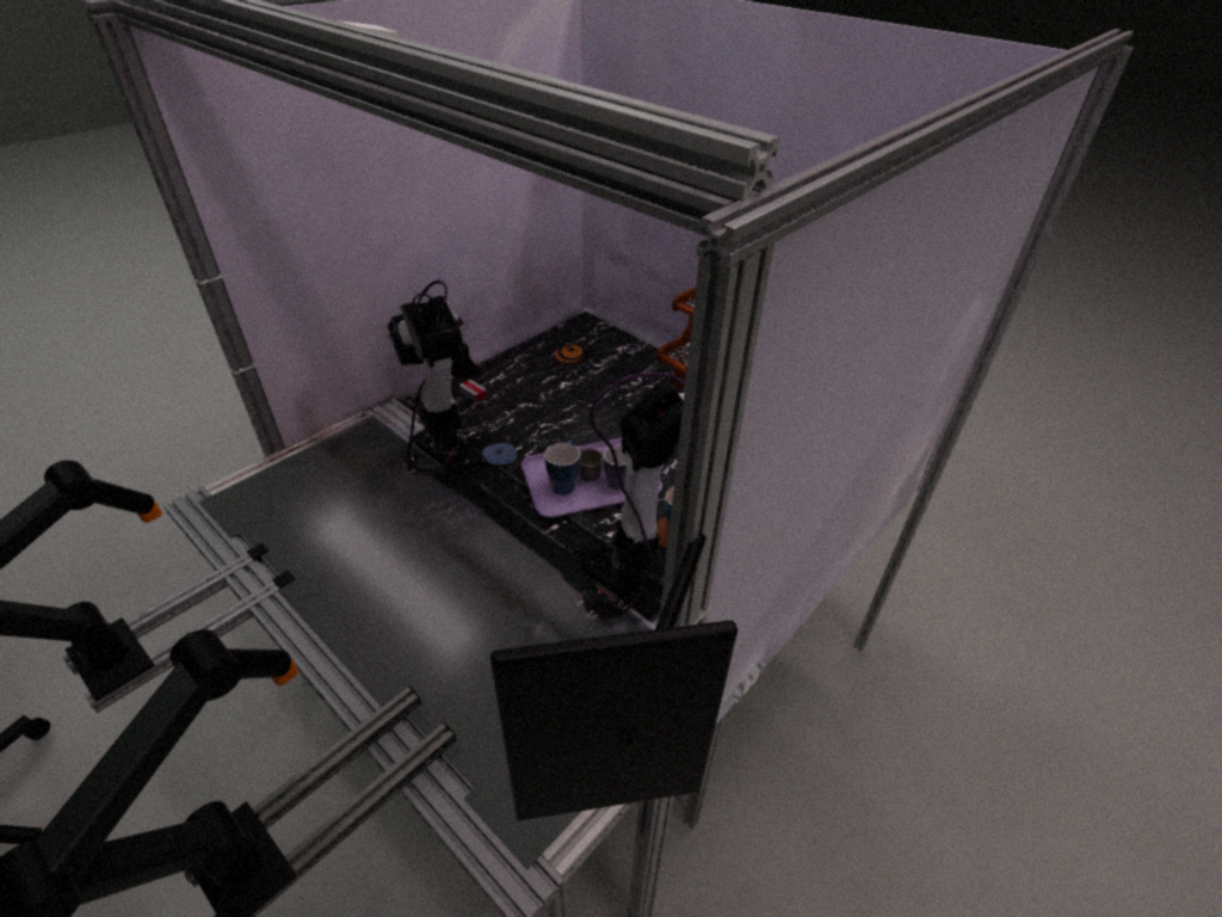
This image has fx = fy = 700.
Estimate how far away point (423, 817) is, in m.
1.108
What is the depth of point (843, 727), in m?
2.040
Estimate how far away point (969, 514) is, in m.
2.723
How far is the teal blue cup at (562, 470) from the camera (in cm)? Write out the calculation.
Physical span: about 12.3 cm
Opposite edges: (562, 443), (562, 495)
Apparent span = 495 - 443 = 52 px
Depth = focal length * physical span / apparent span = 700 * 12.3 / 52 = 165.6 cm
